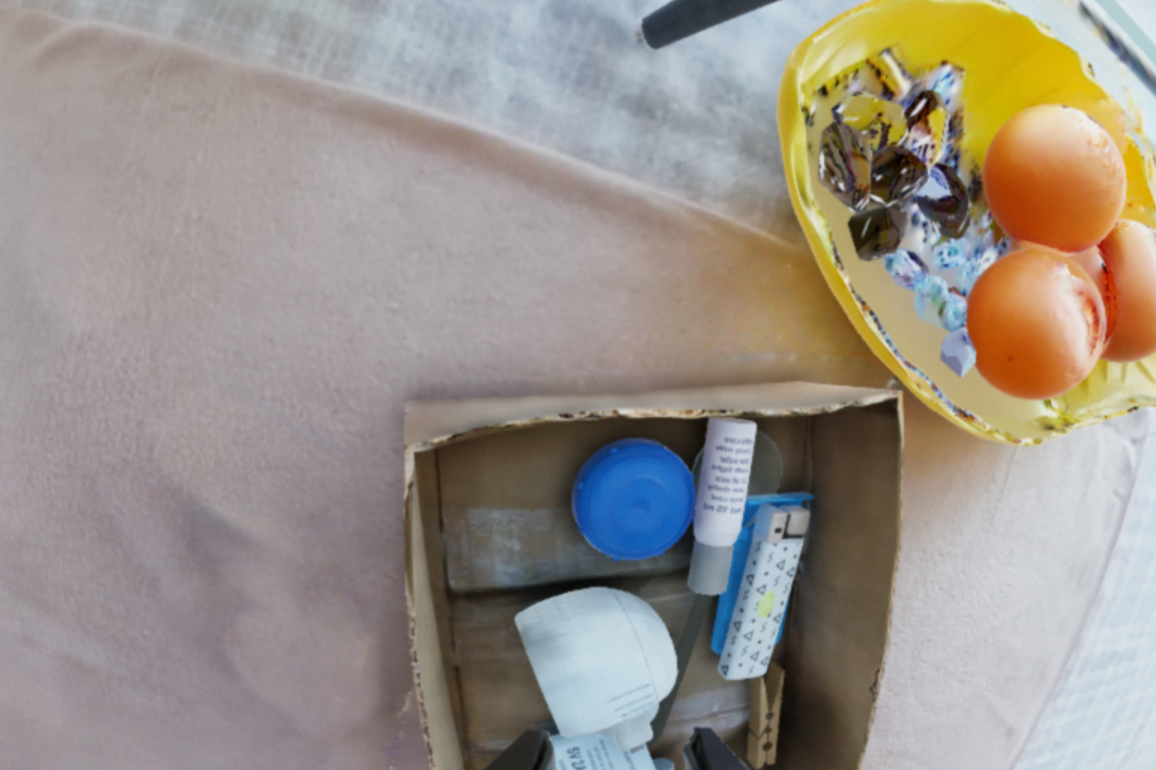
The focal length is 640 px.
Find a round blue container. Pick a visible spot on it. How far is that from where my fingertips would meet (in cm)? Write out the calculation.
Where the fingertips would meet: pixel (624, 763), depth ~ 10.0 cm
Round blue container: pixel (656, 491), depth ~ 24.3 cm
Ahead = object depth - fingertip depth = 24.3 - 10.0 = 14.3 cm
Right of the fingertips ~ 1.0 cm
Down from the fingertips ~ -1.6 cm
Total distance = sqrt(ahead**2 + right**2 + down**2) = sqrt(14.3**2 + 1.0**2 + (-1.6)**2) = 14.4 cm
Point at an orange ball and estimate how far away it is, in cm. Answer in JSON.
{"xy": [1039, 306], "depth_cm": 23.5}
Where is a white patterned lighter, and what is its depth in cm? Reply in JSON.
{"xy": [760, 629], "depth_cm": 25.2}
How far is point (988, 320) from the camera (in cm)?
25.4
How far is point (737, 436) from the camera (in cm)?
24.3
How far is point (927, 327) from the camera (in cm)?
28.4
